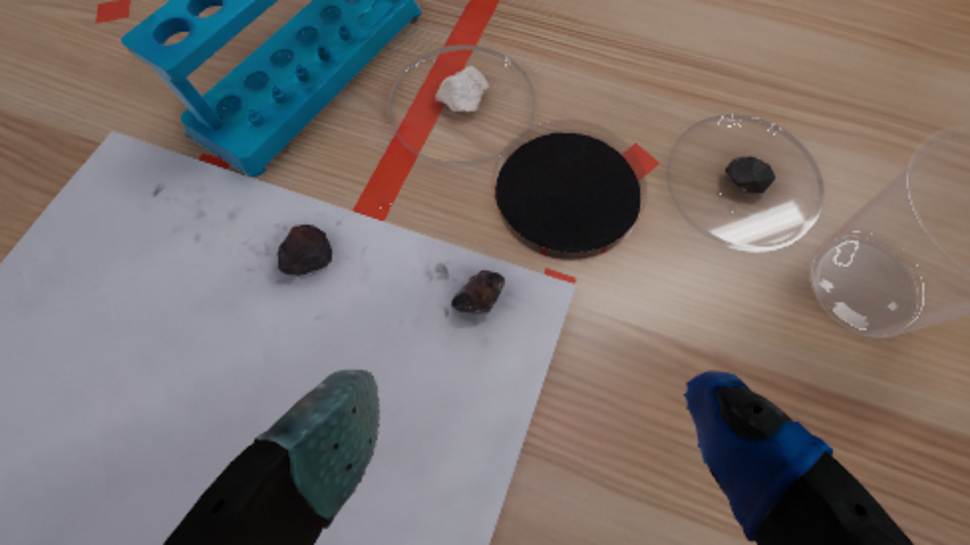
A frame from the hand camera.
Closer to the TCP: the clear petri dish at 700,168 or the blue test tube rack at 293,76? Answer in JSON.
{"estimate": "clear petri dish"}
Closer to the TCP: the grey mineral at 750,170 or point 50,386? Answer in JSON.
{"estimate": "grey mineral at 750,170"}
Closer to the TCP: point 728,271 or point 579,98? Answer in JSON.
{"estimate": "point 728,271"}
